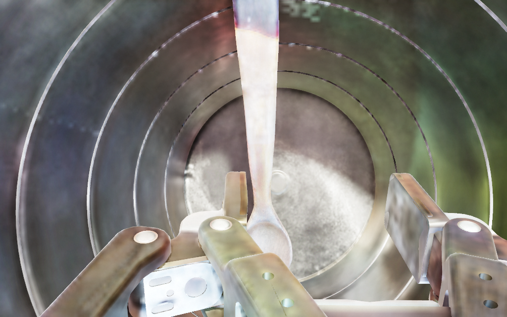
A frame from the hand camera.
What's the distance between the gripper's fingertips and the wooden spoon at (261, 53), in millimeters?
Roughly 100mm.
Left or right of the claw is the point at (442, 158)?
Right, I think.
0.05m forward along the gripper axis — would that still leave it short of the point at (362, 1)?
Yes
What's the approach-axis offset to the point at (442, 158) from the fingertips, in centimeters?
About 11.8cm.
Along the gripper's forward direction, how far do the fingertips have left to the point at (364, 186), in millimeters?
Close to 221mm.
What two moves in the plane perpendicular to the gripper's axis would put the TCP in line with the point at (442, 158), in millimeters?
It's 101mm to the right and 34mm down.
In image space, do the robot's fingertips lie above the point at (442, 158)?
No.
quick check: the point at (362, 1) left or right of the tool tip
Right, no doubt.
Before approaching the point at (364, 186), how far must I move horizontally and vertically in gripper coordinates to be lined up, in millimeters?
You'd move 82mm to the right and 101mm down.
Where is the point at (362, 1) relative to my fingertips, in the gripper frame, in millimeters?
Go 38mm to the right, 62mm up and 105mm forward.
